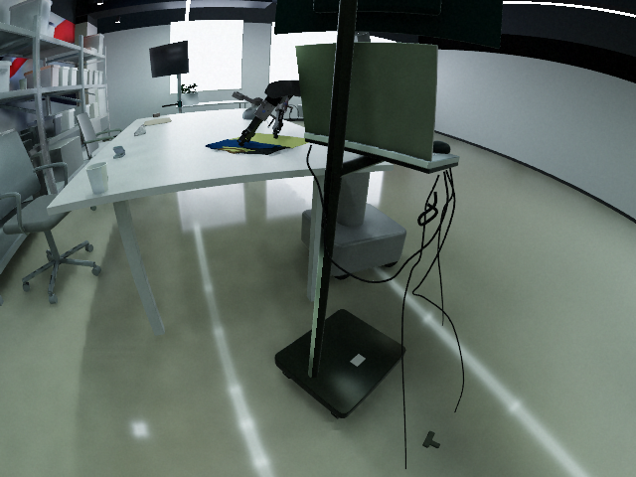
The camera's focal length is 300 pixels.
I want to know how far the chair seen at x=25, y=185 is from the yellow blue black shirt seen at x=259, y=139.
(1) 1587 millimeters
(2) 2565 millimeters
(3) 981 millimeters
1

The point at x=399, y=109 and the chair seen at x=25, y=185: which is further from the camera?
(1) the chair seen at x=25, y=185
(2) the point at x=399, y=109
1

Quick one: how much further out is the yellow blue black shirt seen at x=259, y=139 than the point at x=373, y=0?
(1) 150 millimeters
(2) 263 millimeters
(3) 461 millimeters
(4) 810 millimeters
4

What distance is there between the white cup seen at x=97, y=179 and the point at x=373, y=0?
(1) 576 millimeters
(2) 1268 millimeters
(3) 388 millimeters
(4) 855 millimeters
4

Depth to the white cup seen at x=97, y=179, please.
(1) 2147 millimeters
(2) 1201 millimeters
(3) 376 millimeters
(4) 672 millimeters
4

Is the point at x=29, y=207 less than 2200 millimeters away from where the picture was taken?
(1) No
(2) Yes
2

